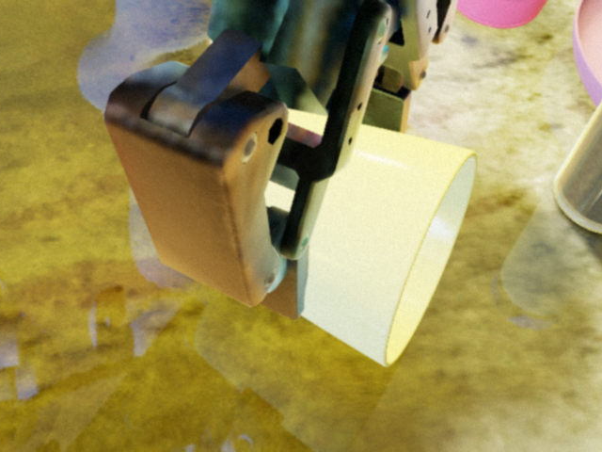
Between the surface at (313, 104) and the surface at (226, 142), what's closest to the camera?
(a) the surface at (313, 104)
(b) the surface at (226, 142)

(b)

How far does the camera sit from the surface at (394, 83)?
(a) 33.5 cm
(b) 14.5 cm
(c) 22.1 cm

(c)

Does the camera see the surface at (391, 123) from a shorter distance than the surface at (176, 128)?
(a) Yes
(b) No

(b)

How far away does the surface at (128, 87) sit from the point where this was shot?
(a) 20.1 cm
(b) 32.9 cm
(c) 12.3 cm

(c)

What's the camera's distance to the surface at (203, 192)?
(a) 5.7 cm
(b) 12.5 cm

(b)

Kindly provide the distance between the surface at (391, 123) and the surface at (203, 192).
(a) 17.2 cm
(b) 12.2 cm
(c) 24.3 cm
(d) 8.6 cm

(b)

Please estimate how far the surface at (176, 128) lies from the surface at (394, 83).
(a) 6.8 cm
(b) 11.8 cm

(b)

